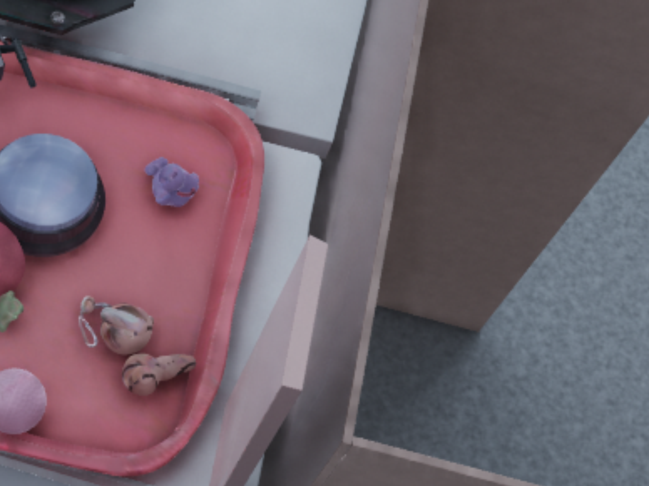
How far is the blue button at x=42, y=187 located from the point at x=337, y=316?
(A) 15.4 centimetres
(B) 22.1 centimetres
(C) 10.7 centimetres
(B)
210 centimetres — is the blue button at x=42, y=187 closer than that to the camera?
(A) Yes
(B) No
(A)
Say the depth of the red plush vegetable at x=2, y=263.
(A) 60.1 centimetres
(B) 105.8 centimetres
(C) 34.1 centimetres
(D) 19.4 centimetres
(B)
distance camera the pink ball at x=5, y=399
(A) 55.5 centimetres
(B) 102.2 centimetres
(B)
